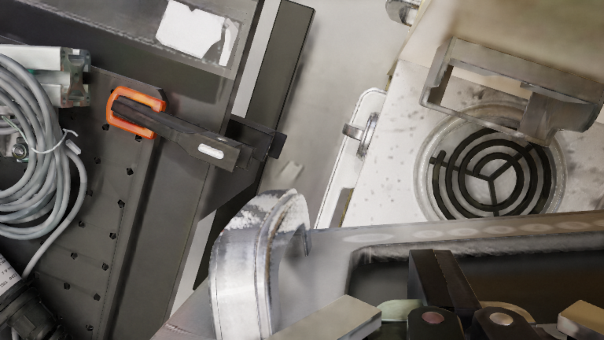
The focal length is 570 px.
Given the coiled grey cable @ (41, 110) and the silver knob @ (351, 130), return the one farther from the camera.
the silver knob
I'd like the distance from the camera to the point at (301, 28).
1016 millimeters
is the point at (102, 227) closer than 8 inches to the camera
no
